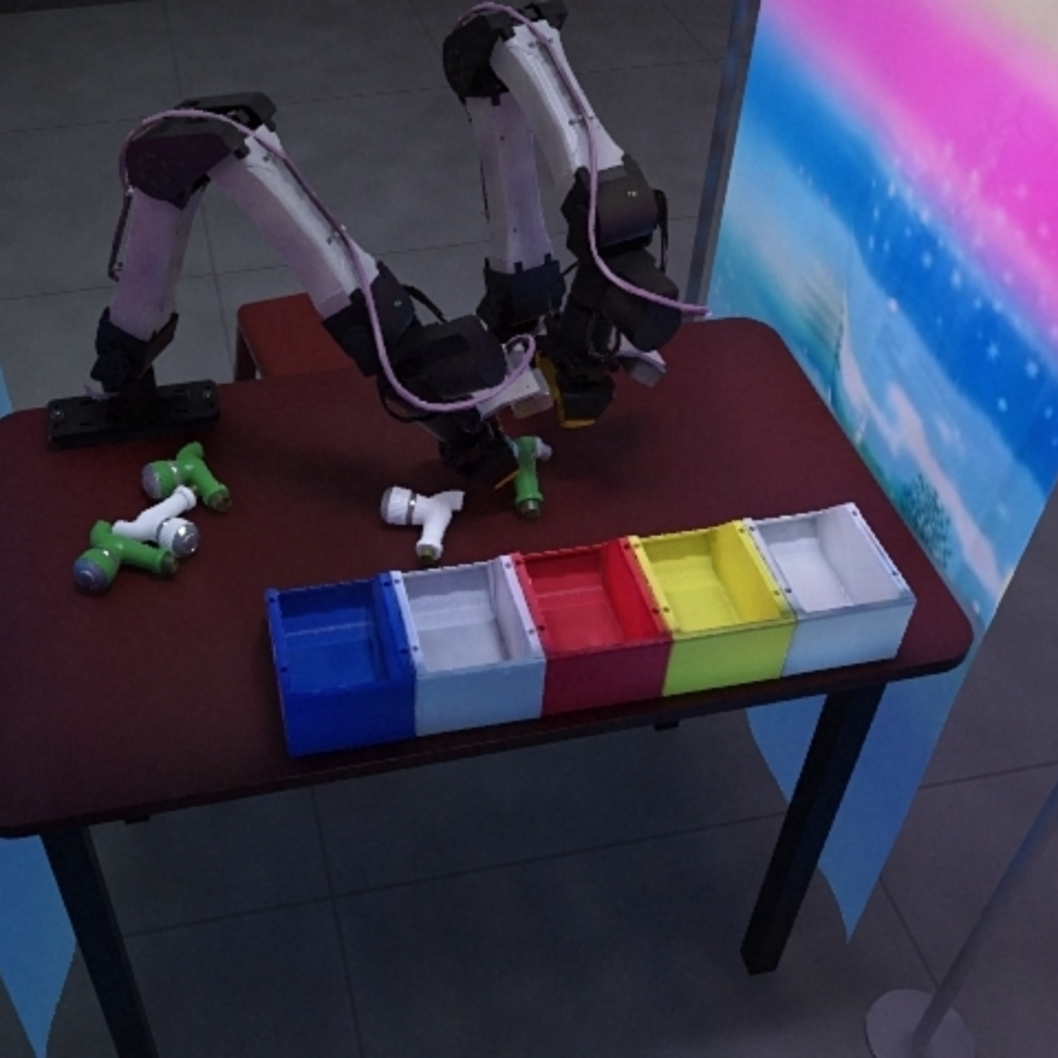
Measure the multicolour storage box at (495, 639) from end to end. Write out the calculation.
Real span ≈ 61.3 cm
Edge pixels: (275, 674), (903, 577)
Apparent span = sqrt((903 - 275)^2 + (674 - 577)^2) = 635 px
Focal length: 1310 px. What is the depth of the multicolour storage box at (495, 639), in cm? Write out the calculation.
Distance from the camera = focal length * real span / apparent span = 1310 * 61.3 / 635 = 126.5 cm
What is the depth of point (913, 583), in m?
1.355
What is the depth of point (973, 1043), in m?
1.745
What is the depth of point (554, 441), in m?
1.527
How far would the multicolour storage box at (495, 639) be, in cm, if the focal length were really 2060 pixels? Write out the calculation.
Distance from the camera = focal length * real span / apparent span = 2060 * 61.3 / 635 = 198.9 cm
